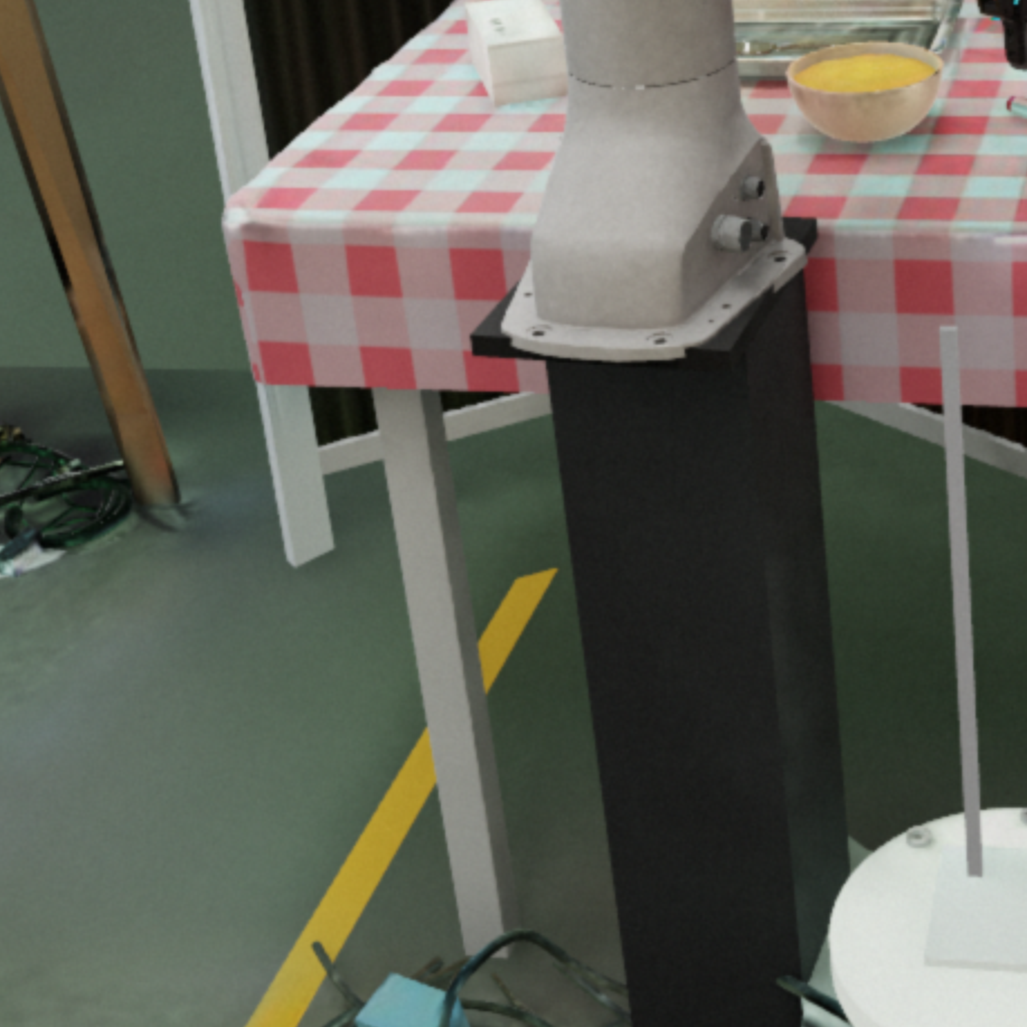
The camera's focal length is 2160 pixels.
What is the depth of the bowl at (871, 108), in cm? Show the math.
Real span ≈ 10.8 cm
Opposite edges: (792, 91), (936, 91)
Apparent span = 936 - 792 = 144 px
Depth = focal length × real span / apparent span = 2160 × 10.8 / 144 = 162.0 cm
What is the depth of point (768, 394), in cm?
143.9
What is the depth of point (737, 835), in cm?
154.5
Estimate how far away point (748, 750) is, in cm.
151.2
